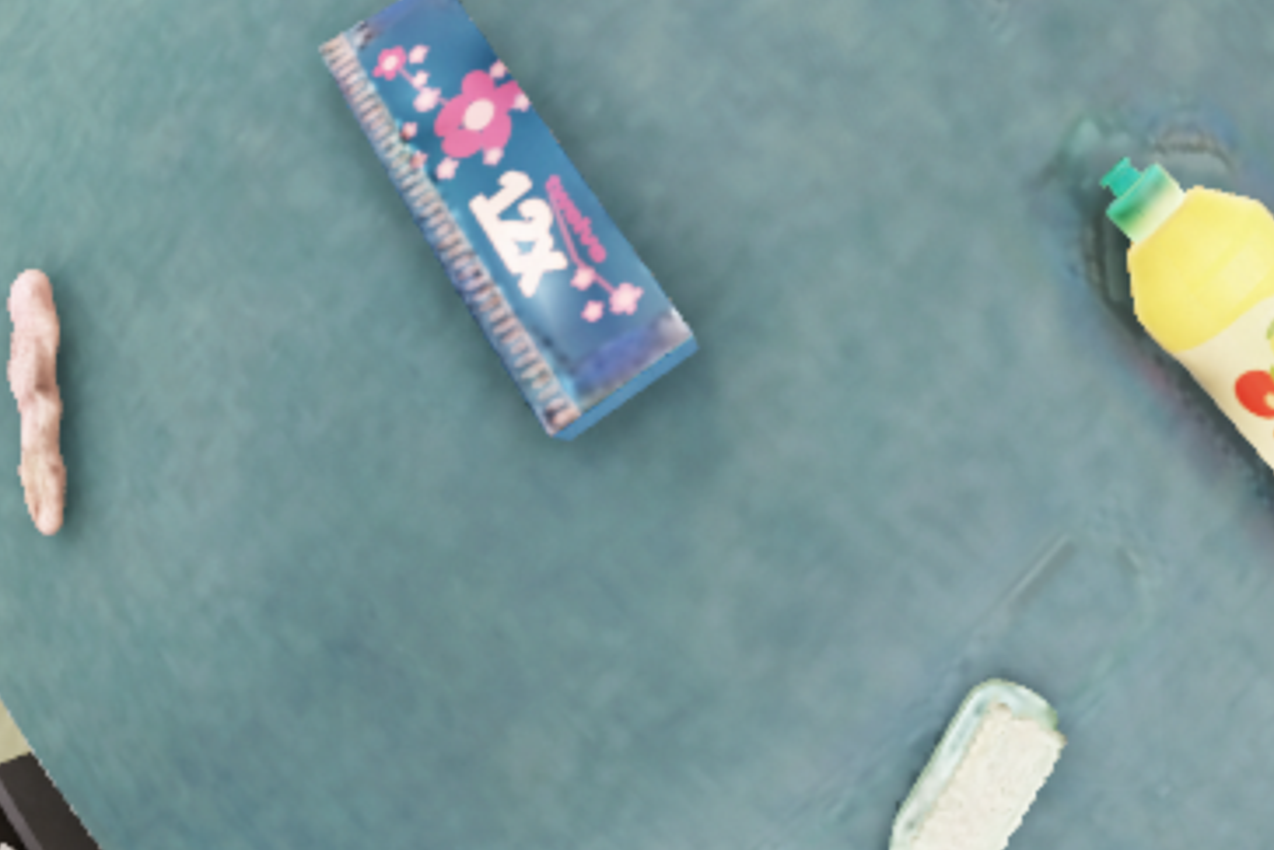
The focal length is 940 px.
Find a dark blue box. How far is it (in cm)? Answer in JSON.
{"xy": [533, 285], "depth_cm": 28.7}
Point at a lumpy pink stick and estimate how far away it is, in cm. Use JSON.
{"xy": [40, 428], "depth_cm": 29.5}
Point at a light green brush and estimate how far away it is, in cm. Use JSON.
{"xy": [992, 785], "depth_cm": 27.9}
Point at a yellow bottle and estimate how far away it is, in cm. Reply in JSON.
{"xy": [1272, 376], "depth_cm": 26.9}
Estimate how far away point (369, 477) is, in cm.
31.3
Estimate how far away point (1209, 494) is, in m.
0.315
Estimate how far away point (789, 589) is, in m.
0.309
